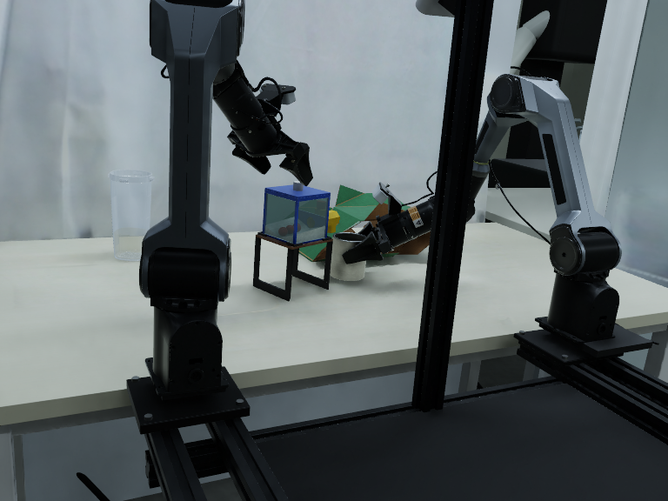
Looking through the camera, the stand at (258, 283) is about 116.7 centimetres away.
The tank at (310, 212) is at a depth of 111.5 centimetres.
The estimated depth of the clear plastic pitcher at (130, 210) from the camera is 122.3 centimetres.
The direct distance between the tank at (310, 212) and the lid at (294, 190) works out to 5.1 centimetres.
Seen from the camera, the lid at (294, 190) lies at a depth of 112.7 centimetres.
Of the surface at (244, 278) and the surface at (486, 371), the more distant from the viewpoint is the surface at (486, 371).
The direct distance between the stand at (258, 283) and the clear plastic pitcher at (130, 210) works out to 29.6 centimetres.
Of the surface at (463, 206) and the surface at (112, 312), the camera is closer to the surface at (463, 206).
